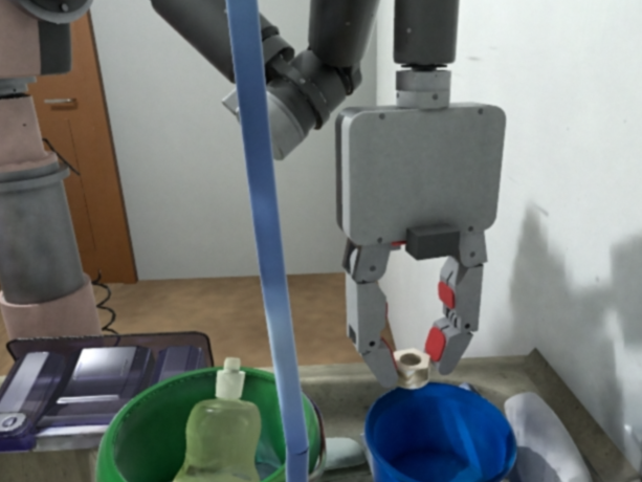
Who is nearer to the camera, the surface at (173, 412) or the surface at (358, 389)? surface at (173, 412)
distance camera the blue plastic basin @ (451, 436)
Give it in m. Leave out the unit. 0.639
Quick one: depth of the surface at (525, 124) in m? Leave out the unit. 0.768
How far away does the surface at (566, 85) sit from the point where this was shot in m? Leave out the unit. 0.637
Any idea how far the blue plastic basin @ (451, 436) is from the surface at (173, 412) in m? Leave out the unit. 0.339
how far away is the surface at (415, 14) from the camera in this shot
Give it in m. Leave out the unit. 0.389
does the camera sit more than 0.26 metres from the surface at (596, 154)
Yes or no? yes
